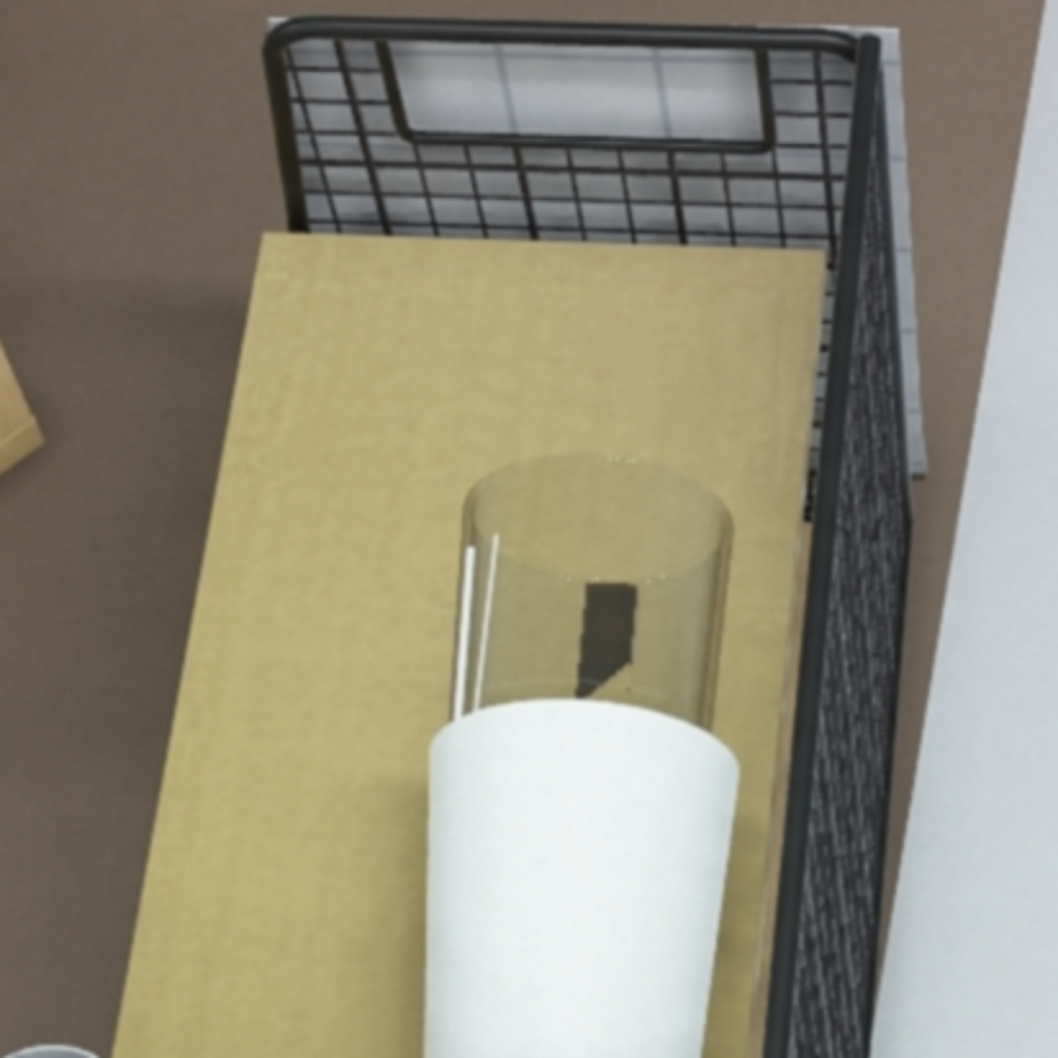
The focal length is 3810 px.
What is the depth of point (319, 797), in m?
0.927
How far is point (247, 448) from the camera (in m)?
0.978
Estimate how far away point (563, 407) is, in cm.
97.6
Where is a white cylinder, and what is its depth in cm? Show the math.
Location: (532, 902)
Opposite edges: (426, 895), (718, 912)
Apparent size = sqrt((718 - 426)^2 + (912 - 895)^2) = 292 px
Real size ≈ 6.6 cm
Distance from the camera = focal length * real size / apparent size = 3810 * 6.6 / 292 = 86.1 cm
